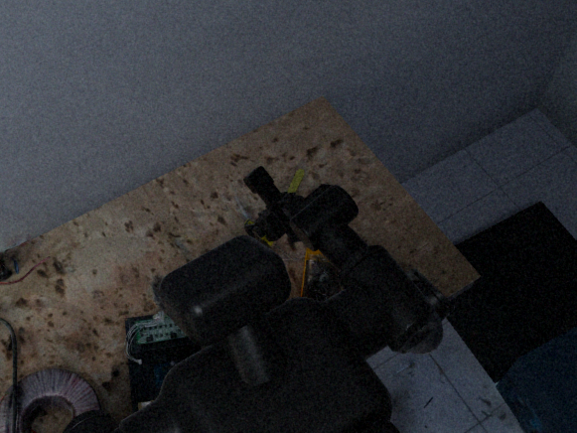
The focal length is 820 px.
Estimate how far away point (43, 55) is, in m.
1.449
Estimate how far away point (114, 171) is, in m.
1.837
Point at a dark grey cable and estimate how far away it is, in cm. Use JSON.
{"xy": [14, 370], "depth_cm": 160.1}
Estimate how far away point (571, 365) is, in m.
2.297
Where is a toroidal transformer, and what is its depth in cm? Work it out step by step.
Position in the image: (60, 393)
Endpoints: (17, 408), (90, 383)
Apparent size = sqrt((90 - 17)^2 + (408 - 383)^2) = 77 px
Physical size: about 14.3 cm
Distance from the camera = focal length * physical size / apparent size = 820 * 14.3 / 77 = 152.3 cm
